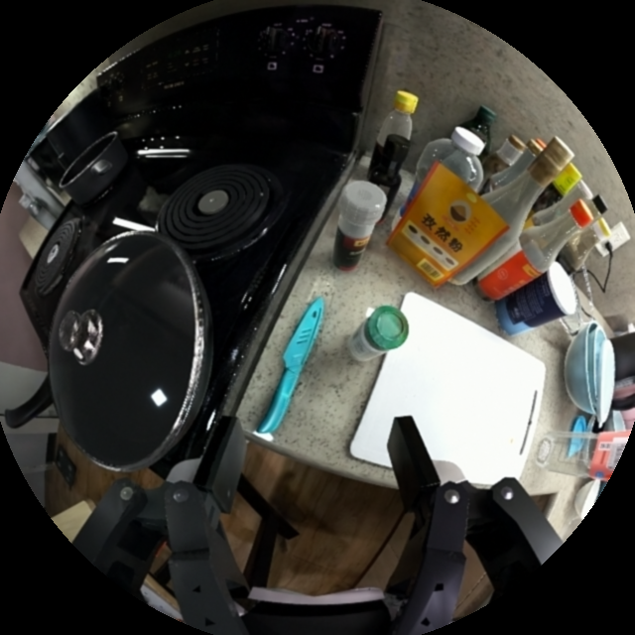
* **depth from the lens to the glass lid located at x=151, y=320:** 16 cm
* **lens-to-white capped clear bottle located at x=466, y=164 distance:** 18 cm
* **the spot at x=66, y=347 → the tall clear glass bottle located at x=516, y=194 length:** 49 cm
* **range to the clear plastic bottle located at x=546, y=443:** 24 cm
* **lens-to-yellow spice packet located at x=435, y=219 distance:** 26 cm
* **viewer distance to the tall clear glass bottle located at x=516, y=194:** 17 cm
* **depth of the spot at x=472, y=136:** 17 cm
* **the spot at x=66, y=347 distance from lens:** 11 cm
